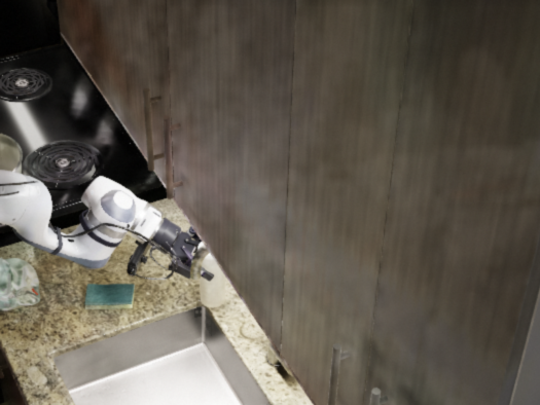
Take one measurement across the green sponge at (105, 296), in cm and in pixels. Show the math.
Real span: about 11.5 cm
Edges: (85, 296), (133, 296)
Span in the image = 133 - 85 = 48 px
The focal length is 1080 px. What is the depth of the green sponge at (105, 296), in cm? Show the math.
Depth = focal length * real span / span in the image = 1080 * 11.5 / 48 = 258.8 cm
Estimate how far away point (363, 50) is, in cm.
121.7
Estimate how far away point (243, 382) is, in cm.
256.3
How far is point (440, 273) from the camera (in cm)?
120.4
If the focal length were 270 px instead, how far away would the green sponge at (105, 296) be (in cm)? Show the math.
Depth = focal length * real span / span in the image = 270 * 11.5 / 48 = 64.7 cm
